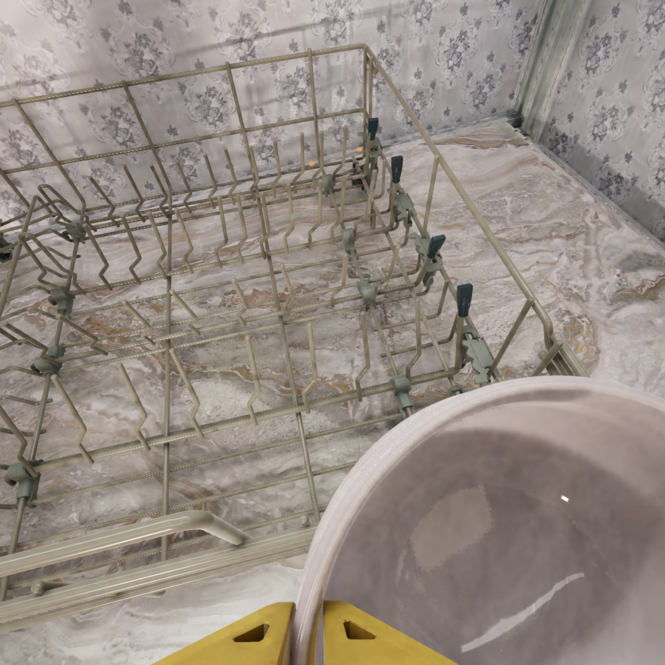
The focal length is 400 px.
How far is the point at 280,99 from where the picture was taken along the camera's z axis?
1.725 ft

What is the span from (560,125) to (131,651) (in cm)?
80.7

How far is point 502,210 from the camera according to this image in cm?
50.3

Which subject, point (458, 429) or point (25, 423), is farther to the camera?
point (25, 423)

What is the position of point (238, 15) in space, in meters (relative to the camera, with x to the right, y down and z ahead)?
(-0.105, -0.355, 0.443)

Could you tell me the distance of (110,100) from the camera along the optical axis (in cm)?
46.4

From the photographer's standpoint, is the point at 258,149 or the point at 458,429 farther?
the point at 258,149

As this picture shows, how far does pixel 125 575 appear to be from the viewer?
0.158 metres

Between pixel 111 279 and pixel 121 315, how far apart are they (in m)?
0.064

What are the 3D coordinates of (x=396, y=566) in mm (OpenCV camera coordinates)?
(20, 73, 124)

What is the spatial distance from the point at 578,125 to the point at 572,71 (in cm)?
7.3

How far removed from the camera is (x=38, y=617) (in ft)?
0.664

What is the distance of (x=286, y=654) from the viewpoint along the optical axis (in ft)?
0.221

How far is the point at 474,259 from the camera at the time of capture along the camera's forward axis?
1.504 feet

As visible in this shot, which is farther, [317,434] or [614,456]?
[317,434]

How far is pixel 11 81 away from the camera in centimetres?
42.1

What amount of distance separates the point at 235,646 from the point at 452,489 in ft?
0.281
